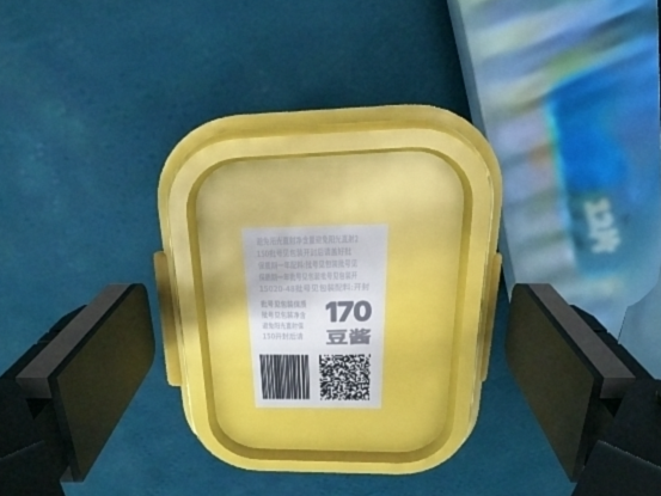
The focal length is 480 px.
Give me the range from the camera to the point at 424,28.
A: 534 millimetres B: 274 millimetres C: 73 millimetres D: 141 millimetres
Answer: D
In this picture, how far from the camera is the point at 451,328?
A: 68 millimetres B: 115 millimetres
Answer: B
So how far away from us is the point at 106,161 in this picture?
A: 158 millimetres B: 1380 millimetres C: 325 millimetres D: 670 millimetres
Answer: A
